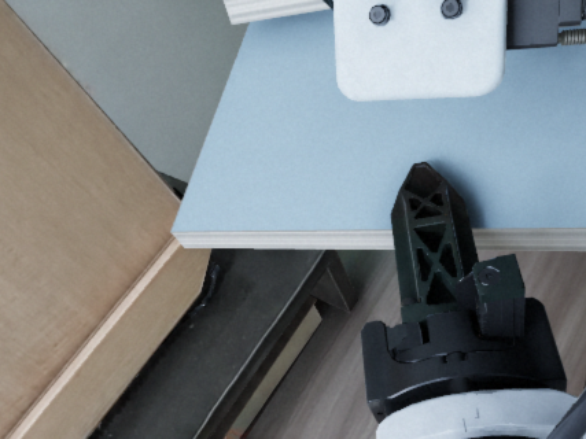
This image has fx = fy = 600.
* **closer to camera (pixel column 530, row 19 vs pixel column 89, row 213):** pixel column 530, row 19
* **distance from camera to pixel column 76, row 372:** 0.327 meters
* **foreground pick, pixel column 144, row 209 vs pixel column 213, row 210:** pixel column 213, row 210
* **distance camera to pixel column 401, row 78:** 0.179 meters
* **pixel column 489, row 371 depth value:** 0.181 meters
